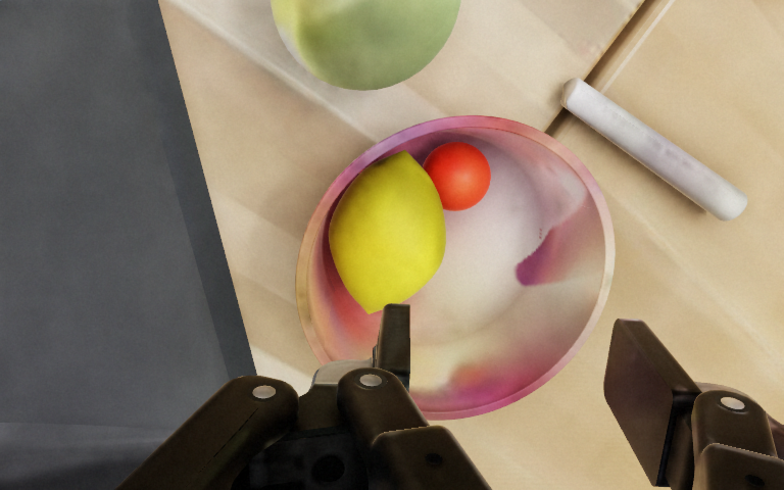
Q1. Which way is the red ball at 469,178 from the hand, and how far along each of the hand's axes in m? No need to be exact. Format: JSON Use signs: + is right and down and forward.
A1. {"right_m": 0.00, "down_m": -0.02, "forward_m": 0.10}

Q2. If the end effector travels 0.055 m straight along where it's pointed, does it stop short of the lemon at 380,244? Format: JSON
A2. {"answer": true}

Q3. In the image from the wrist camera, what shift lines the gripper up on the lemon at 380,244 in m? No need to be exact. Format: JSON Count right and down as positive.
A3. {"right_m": -0.04, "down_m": 0.00}

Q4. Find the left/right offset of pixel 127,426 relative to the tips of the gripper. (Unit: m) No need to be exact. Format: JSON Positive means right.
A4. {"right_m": -0.15}

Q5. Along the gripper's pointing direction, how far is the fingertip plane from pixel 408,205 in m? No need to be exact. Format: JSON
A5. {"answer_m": 0.09}

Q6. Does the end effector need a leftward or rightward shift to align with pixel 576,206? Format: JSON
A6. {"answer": "right"}

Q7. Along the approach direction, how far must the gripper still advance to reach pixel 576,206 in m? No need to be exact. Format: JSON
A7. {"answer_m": 0.10}

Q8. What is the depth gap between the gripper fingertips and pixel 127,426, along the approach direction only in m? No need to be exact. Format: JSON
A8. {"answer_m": 0.10}

